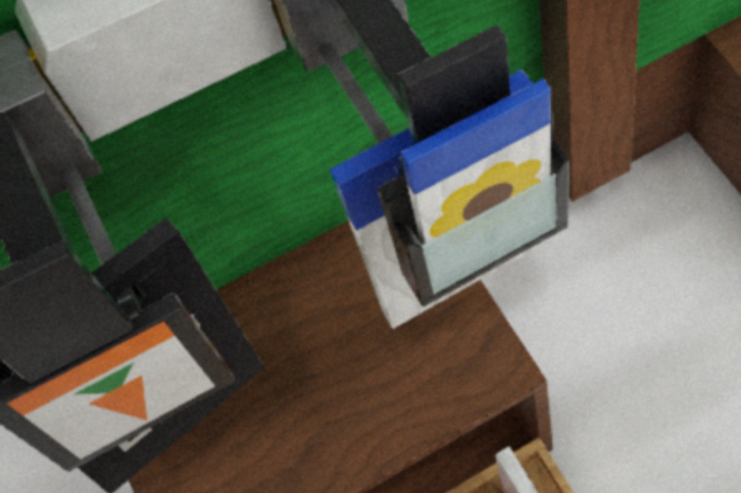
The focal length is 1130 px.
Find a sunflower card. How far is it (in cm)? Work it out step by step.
Pixel: (444, 186)
Opposite edges: (410, 198), (550, 127)
Span in pixels = √((550 − 410)² + (198 − 127)²) = 157 px
Real span ≈ 3.1 cm
Distance from the camera = focal length × real span ÷ span in pixels = 1130 × 3.1 ÷ 157 = 22.3 cm
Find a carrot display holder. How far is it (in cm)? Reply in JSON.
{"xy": [96, 402], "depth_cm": 21.8}
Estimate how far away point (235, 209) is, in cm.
34.0
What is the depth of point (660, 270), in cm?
43.6
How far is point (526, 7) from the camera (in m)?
0.342
